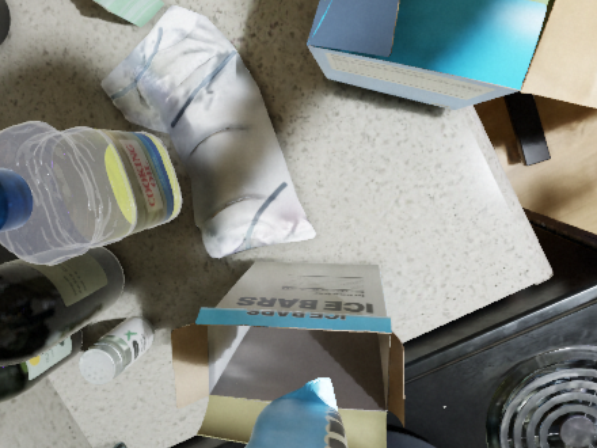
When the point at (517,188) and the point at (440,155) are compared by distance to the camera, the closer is the point at (440,155).
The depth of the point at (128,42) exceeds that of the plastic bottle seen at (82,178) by 19.2 centimeters.
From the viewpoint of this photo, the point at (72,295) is 48.4 centimeters away.
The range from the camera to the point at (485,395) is 52.9 centimeters.
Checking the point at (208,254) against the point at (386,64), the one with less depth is the point at (386,64).
